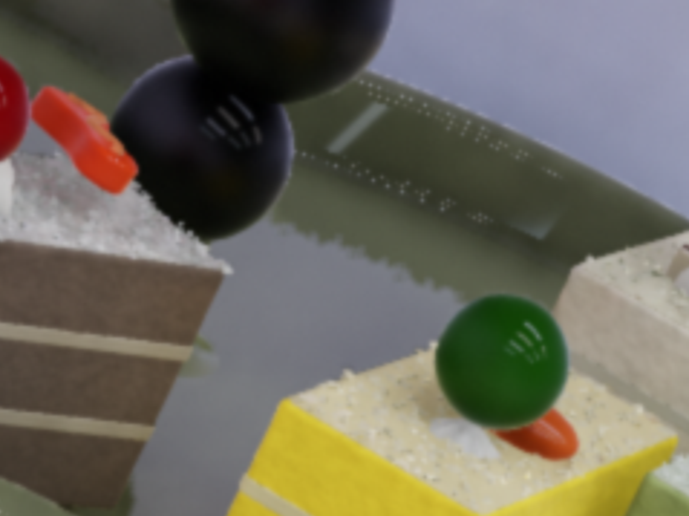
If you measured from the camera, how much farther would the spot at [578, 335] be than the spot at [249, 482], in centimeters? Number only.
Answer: 9.6
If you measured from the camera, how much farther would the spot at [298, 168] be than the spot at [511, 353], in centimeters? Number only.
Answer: 19.5
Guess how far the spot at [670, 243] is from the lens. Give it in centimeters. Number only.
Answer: 75.1
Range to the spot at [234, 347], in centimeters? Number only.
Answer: 74.1
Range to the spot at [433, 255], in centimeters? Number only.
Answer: 81.7
